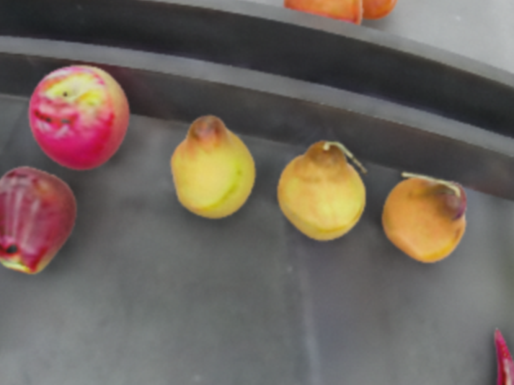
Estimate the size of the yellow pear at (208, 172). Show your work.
Physical size ≈ 7.6 cm
Endpoints: (179, 202), (241, 140)
Size in the image = sqrt((241 - 179)^2 + (202 - 140)^2) = 88 px
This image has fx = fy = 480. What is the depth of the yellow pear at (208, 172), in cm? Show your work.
Depth = focal length * physical size / size in the image = 480 * 7.6 / 88 = 41.5 cm
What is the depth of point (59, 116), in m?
0.371
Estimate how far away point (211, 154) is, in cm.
38.0
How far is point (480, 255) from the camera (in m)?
0.458
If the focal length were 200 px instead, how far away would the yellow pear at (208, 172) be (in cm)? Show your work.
Depth = focal length * physical size / size in the image = 200 * 7.6 / 88 = 17.3 cm
